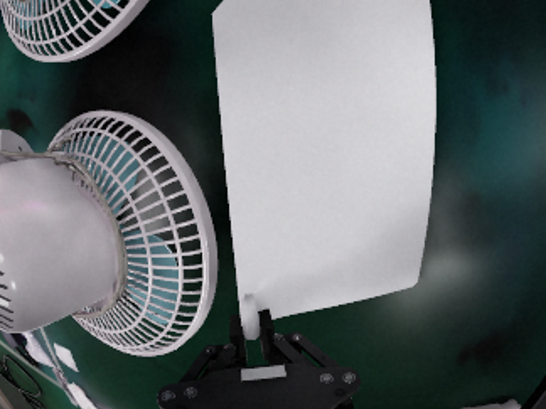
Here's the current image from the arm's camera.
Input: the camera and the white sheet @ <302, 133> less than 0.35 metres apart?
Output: yes
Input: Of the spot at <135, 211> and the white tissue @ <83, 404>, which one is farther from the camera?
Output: white tissue @ <83, 404>
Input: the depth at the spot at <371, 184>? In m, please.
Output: 0.178
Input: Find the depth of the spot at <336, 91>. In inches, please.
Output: 6.3
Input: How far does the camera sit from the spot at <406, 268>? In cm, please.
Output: 20.0
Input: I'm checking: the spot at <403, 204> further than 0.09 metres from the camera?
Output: yes
